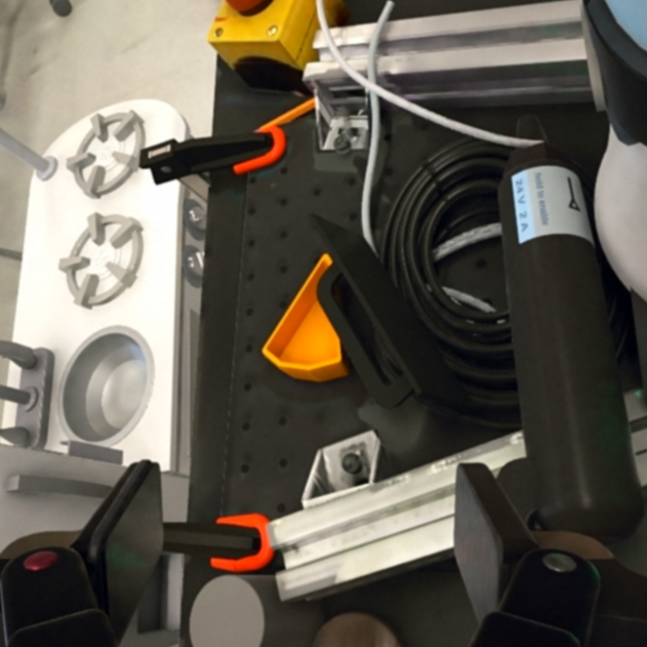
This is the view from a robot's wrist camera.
### Distance of the toy tap knob near x=8, y=435 from the lens? Answer in metres. Leave out the unit.
0.867

### camera-to-spot at x=150, y=64 minus camera-to-black orange clamp near x=272, y=139? Answer in metres. Leave out the unit.
1.300

### How far into the scene is the black flat bracket near x=446, y=386, counting from the camera? Answer in metres. Leave out the unit.
0.328

### depth from camera for the long black cylinder near x=599, y=457
Answer in metres. Leave out the unit.
0.247

### Give me the depth of the spot at x=92, y=91. Answer in metres. Leave out the unit.
1.862

### i need the depth for the spot at x=291, y=30
Answer in metres. Leave out the unit.
0.459

### The spot at x=13, y=295 or the spot at x=152, y=555: which one is nearer the camera?
spot at x=152, y=555

### If I'm looking through this camera, how far away is the spot at x=23, y=414? Answer in metres. Leave out the unit.
0.912

